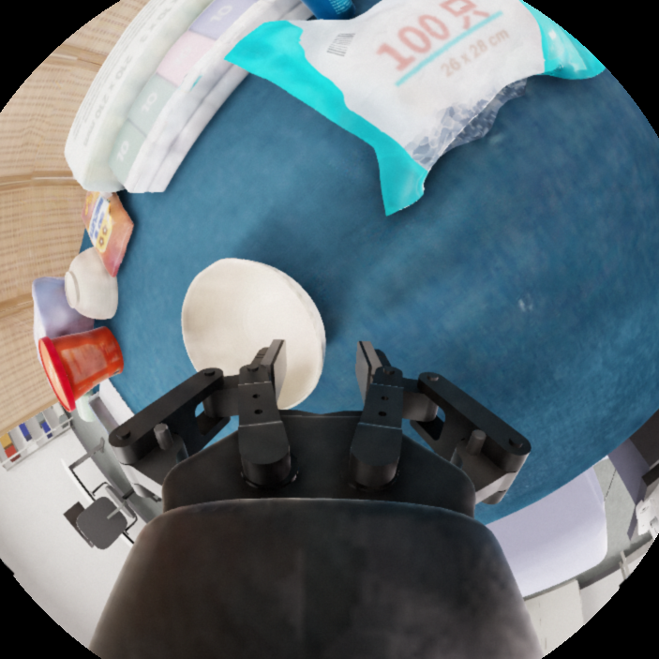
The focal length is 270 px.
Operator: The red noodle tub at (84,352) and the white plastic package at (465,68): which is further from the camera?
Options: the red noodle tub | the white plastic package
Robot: the red noodle tub
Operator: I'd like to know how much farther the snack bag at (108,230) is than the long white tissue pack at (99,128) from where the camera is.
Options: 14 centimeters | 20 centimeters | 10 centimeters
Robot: 10 centimeters
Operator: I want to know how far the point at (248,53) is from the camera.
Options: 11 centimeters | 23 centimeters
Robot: 11 centimeters
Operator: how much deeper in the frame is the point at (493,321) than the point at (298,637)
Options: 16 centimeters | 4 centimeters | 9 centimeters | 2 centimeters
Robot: 16 centimeters
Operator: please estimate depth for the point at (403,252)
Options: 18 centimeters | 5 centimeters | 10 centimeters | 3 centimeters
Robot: 18 centimeters
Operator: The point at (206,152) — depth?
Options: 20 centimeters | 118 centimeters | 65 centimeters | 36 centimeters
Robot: 20 centimeters
